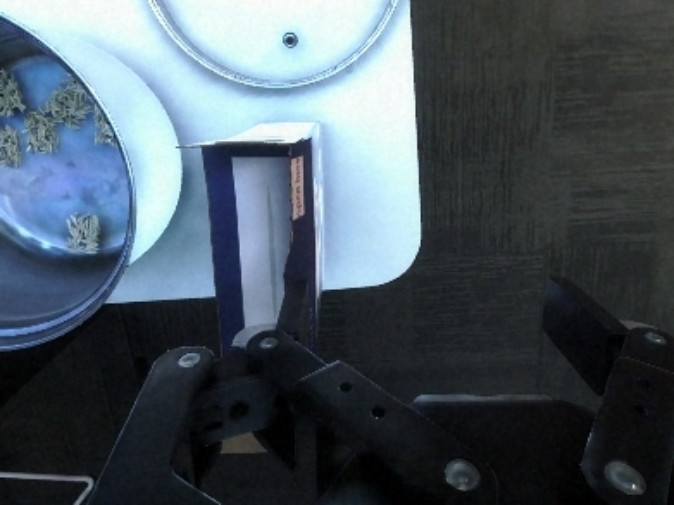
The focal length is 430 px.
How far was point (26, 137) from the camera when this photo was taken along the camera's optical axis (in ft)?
0.944

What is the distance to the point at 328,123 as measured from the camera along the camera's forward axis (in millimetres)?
287

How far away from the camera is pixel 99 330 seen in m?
0.988

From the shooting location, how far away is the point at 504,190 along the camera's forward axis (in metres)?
0.928

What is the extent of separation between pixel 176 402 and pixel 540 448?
7.2 centimetres

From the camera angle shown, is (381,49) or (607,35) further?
(607,35)

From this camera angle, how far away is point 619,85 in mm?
836

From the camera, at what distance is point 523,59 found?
0.821 m

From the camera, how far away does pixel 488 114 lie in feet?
2.838

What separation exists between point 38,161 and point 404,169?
25.4 centimetres

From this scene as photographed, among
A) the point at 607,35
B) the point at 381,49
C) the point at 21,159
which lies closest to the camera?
the point at 381,49

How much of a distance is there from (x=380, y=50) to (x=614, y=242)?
93.9cm

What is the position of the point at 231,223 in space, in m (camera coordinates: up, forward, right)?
(0.015, 0.182, -0.044)

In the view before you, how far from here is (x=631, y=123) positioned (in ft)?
2.838

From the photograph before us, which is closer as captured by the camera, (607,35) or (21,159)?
(21,159)

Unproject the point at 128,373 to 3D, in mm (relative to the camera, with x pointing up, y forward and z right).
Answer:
(-255, 1029, -467)

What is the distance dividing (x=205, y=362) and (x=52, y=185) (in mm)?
267

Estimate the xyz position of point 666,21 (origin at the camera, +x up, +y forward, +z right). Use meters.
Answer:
(0.477, 0.786, 0.673)

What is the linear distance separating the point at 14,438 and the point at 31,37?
135.0 cm

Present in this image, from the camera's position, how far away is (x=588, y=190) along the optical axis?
3.030 ft

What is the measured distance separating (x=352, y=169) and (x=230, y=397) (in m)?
0.216

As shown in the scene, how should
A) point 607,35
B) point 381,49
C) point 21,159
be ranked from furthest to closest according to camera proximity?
point 607,35
point 21,159
point 381,49
